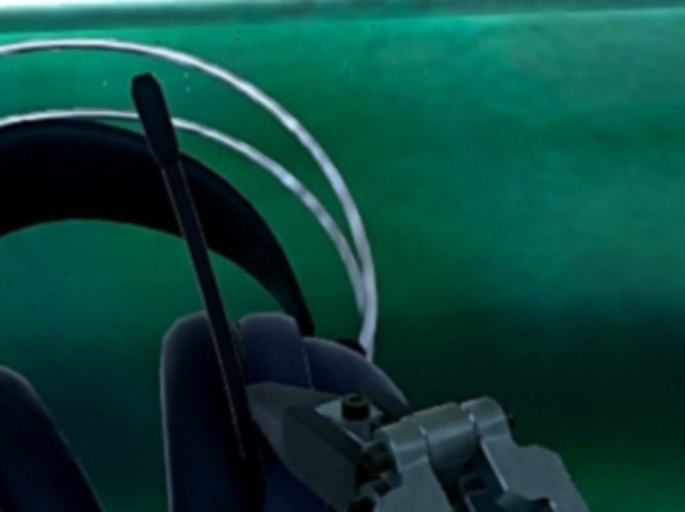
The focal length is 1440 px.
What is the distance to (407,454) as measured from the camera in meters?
0.232

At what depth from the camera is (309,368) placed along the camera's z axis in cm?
32.0

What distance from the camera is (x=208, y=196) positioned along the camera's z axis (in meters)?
0.396

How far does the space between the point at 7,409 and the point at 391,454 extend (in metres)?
0.103

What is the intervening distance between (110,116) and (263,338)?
152 mm

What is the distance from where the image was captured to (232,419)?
29.9cm

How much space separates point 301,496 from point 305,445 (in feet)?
0.110

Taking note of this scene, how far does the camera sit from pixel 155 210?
0.414m

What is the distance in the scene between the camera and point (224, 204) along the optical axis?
0.393 metres

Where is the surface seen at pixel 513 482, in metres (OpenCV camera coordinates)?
(0.028, 0.038, 0.236)

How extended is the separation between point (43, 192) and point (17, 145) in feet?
0.066

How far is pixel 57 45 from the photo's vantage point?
42.6 centimetres

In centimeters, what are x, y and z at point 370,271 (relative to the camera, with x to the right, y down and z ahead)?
(0.8, 0.4, 38.2)

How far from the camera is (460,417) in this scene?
23.9 centimetres

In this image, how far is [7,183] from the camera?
40.5 centimetres

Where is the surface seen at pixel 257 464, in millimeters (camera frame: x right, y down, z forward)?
(-18, 43, 294)
